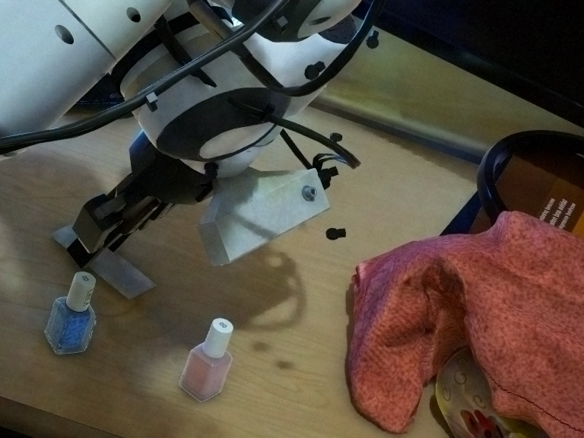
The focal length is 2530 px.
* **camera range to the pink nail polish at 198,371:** 6.6 feet
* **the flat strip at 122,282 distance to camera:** 6.9 feet
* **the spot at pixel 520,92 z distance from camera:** 7.3 feet
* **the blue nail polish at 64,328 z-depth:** 6.5 feet
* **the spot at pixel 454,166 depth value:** 7.9 feet
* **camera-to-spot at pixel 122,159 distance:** 7.4 feet
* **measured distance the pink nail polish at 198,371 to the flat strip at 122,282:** 0.4 feet
